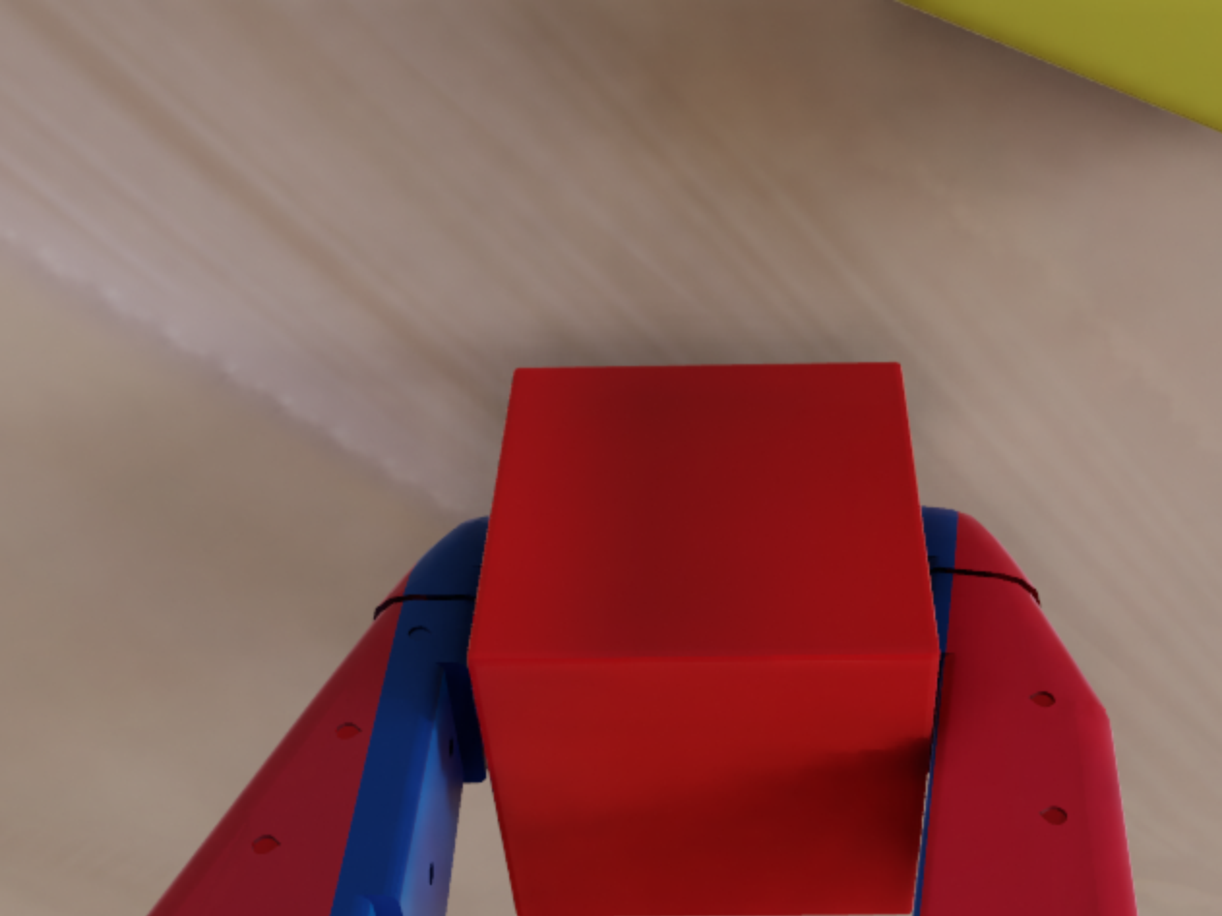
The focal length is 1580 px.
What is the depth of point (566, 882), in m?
0.118
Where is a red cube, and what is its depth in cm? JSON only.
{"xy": [667, 692], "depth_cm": 10.3}
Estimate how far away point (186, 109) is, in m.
0.129
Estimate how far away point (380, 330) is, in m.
0.144
